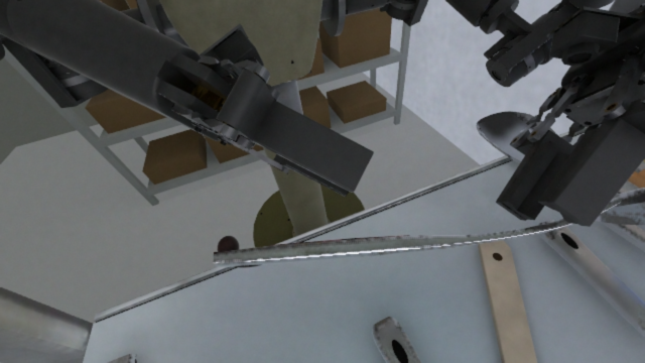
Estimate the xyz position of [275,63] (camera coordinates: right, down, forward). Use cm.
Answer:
(-10.2, -25.7, 53.9)

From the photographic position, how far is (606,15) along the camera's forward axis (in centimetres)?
15.7

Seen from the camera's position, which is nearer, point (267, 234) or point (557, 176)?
point (557, 176)

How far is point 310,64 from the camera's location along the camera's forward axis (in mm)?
583

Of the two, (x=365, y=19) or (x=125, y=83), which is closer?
(x=125, y=83)

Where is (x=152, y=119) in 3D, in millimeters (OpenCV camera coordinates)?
(-1082, -395, 1584)

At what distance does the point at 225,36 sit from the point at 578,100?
25.3 centimetres

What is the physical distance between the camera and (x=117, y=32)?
0.13 meters

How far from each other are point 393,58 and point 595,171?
1954mm

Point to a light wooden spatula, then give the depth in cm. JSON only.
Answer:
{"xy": [520, 352], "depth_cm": 20.2}

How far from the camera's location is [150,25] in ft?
1.47

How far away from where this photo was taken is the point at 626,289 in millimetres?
210

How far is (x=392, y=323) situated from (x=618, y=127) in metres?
0.20

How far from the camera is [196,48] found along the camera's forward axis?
49.6 centimetres

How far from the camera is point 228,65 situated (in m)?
0.12

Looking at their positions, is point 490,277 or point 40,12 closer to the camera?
point 40,12

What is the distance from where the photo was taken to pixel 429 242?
5.95 inches

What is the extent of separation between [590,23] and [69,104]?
766mm
